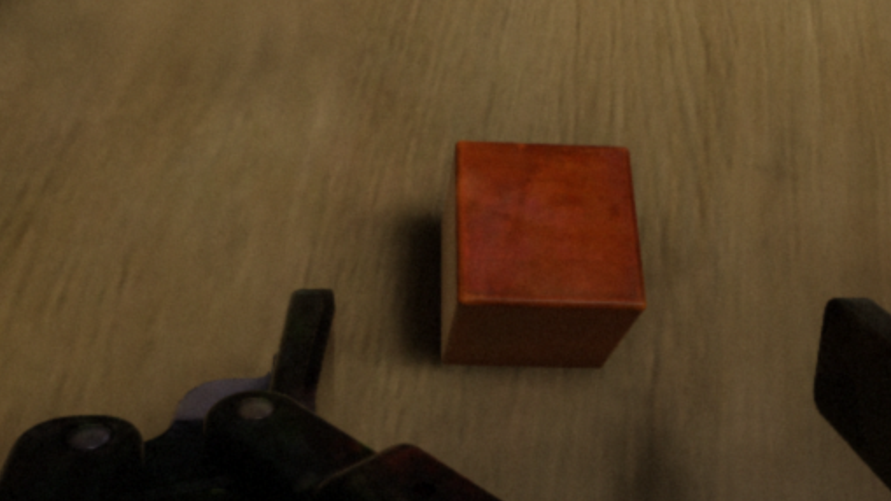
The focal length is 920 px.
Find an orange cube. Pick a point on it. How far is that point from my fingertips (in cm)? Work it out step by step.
Where the fingertips would meet: pixel (567, 312), depth: about 17.4 cm
Orange cube: pixel (573, 281), depth: about 18.8 cm
Ahead = object depth - fingertip depth = 18.8 - 17.4 = 1.4 cm
Right of the fingertips: about 0.3 cm
Down from the fingertips: about -0.4 cm
Distance = sqrt(ahead^2 + right^2 + down^2) = sqrt(1.4^2 + 0.3^2 + (-0.4)^2) = 1.5 cm
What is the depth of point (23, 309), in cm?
21.9
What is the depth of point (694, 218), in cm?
24.3
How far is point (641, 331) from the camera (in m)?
0.227
